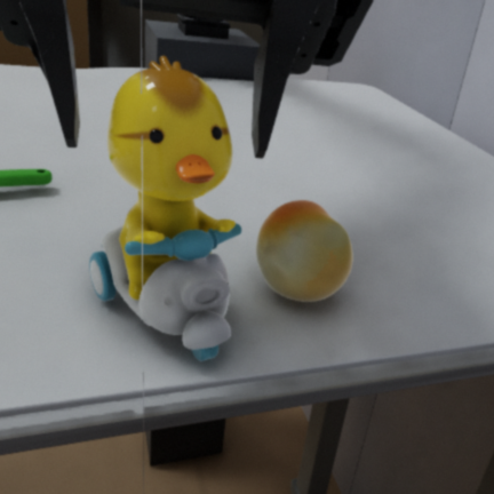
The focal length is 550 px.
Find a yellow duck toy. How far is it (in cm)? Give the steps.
Position in the image: (186, 236)
Edges: (156, 329), (182, 69)
Size in pixels = √((182 − 156)² + (329 − 69)²) = 261 px
True size ≈ 11.1 cm
Distance from the camera = focal length × true size ÷ size in pixels = 550 × 11.1 ÷ 261 = 23.4 cm
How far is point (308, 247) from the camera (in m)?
0.28
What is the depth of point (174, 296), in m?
0.24
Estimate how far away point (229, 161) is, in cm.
23.7
